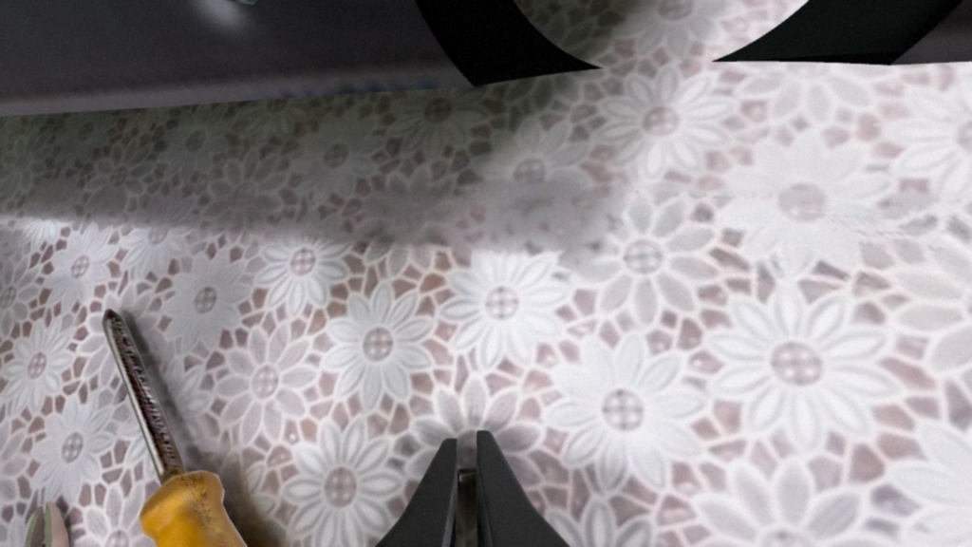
Which way and how far, horizontally and vertically, to line the fingers up with the silver nippers? Measure in meters. Round it.
=> 0.13 m to the left and 0.04 m down
